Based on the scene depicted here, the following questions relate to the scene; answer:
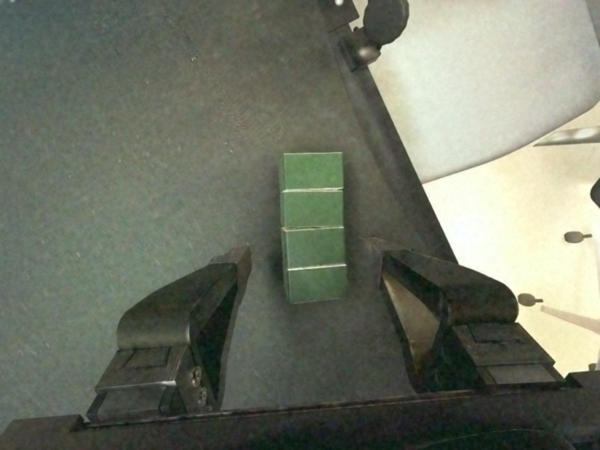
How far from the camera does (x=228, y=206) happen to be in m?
0.180

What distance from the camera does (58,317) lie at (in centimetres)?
17.0

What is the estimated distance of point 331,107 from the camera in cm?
18.5

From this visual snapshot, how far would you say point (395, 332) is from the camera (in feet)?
0.671

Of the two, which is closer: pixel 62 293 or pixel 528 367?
pixel 528 367

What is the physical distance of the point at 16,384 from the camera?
0.556ft

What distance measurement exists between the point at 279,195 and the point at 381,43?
11.9cm

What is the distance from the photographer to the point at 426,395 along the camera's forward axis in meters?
0.063

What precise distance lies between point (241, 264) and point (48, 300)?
14.4 centimetres

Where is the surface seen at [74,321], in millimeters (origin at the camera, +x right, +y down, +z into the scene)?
(-151, 65, 172)

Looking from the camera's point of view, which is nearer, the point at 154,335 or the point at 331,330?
the point at 154,335

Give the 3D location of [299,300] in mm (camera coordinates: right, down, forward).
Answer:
(-1, 45, 152)

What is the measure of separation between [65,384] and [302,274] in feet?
0.589

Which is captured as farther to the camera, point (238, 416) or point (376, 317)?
point (376, 317)

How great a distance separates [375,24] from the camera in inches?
6.39

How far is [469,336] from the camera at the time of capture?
72mm

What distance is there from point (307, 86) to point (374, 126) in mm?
57
